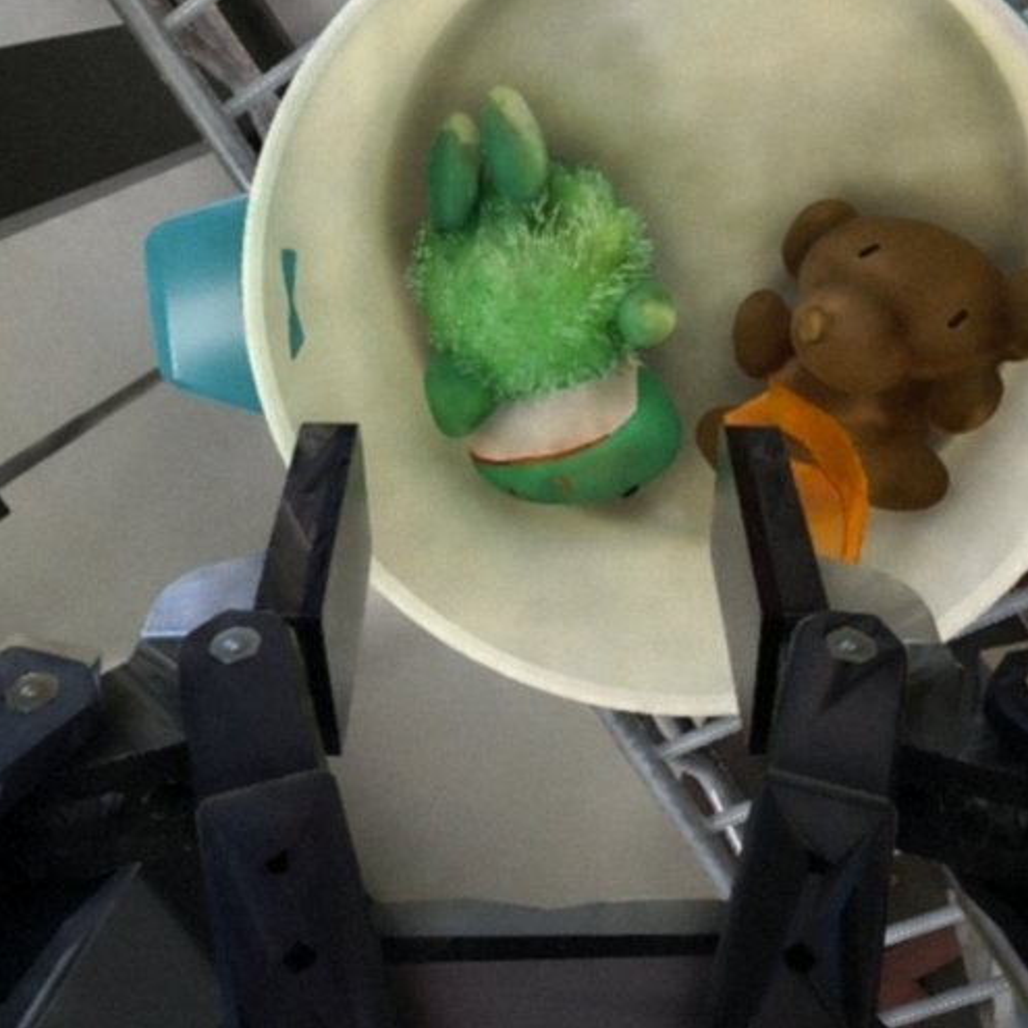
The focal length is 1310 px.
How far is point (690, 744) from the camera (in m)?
0.275
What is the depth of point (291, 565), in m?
0.144
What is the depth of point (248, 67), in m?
0.271
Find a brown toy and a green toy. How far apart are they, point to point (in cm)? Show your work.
Brown toy: pixel (927, 354), depth ≈ 20.9 cm
Green toy: pixel (549, 300), depth ≈ 21.6 cm
Gap in the image plane ≈ 6.1 cm
Depth gap = 21.6 − 20.9 = 0.7 cm
Distance = √(gap in the image plane² + depth gap²) = √(6.1² + 0.7²) = 6.1 cm
